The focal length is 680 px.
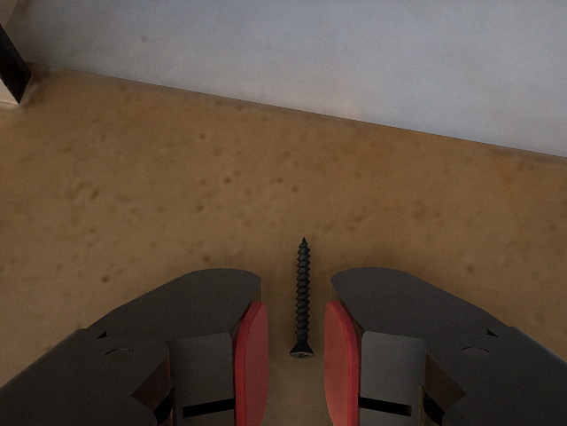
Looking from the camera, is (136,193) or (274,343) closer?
(274,343)

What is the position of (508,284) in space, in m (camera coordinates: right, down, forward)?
(0.078, 0.025, 0.234)

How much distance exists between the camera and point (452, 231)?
0.242m

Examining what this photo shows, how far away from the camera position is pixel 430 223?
0.243 meters

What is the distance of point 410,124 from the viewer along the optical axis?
0.282m

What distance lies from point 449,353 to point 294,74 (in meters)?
0.175

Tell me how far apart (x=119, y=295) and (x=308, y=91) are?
0.118 m

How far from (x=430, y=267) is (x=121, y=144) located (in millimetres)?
123

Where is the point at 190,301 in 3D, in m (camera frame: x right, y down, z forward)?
(-0.025, 0.023, 0.180)

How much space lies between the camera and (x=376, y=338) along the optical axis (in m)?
0.160

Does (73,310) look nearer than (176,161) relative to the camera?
Yes

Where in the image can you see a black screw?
(300, 332)

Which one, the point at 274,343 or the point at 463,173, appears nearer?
the point at 274,343

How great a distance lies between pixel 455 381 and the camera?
13.3 cm

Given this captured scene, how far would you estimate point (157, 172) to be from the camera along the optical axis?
25.3 centimetres

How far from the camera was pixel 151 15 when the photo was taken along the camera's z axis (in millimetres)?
306

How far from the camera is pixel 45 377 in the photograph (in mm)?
136

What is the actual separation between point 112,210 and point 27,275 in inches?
1.47
